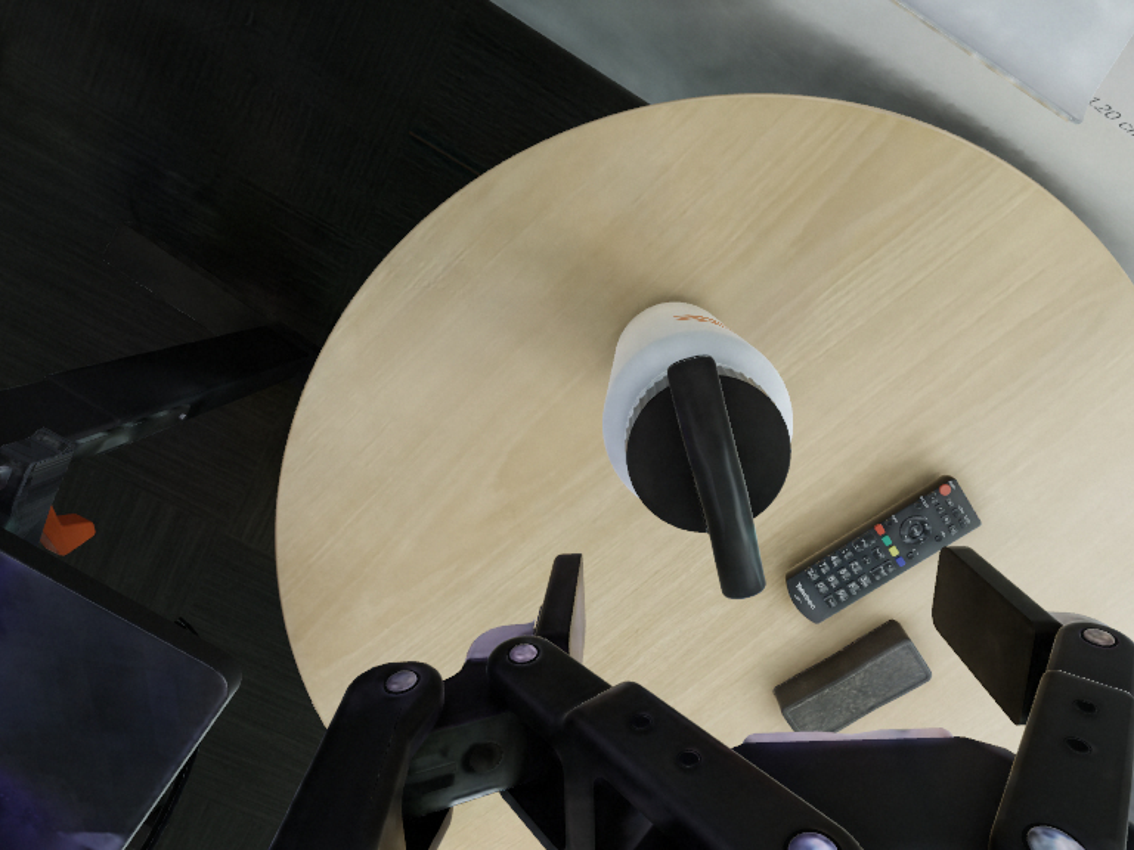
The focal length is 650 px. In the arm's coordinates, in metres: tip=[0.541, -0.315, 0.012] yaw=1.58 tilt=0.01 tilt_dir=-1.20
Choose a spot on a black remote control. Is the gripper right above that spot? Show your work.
Black remote control: pixel (845, 582)
Going straight down, the gripper lands at: (725, 491)
Gap right in the image ≈ 0.136 m
Gap up in the image ≈ -0.176 m
Image right, in the arm's axes = (cos(yaw), sin(yaw)) = (cos(1.58), sin(1.58)) = (-0.009, 1.000)
Image up, in the arm's axes = (-sin(yaw), cos(yaw)) = (-1.000, -0.009)
Move = gap right × image right + gap up × image up = 0.136 × (-0.009, 1.000) + (-0.176) × (-1.000, -0.009) = (0.175, 0.138) m
Goal = tip + move = (0.541, -0.315) + (0.175, 0.138) = (0.716, -0.177) m
Length of the move = √(0.175² + 0.138²) = 0.223 m
Lined up (within 0.02 m)? 0.223 ≥ 0.02, so no
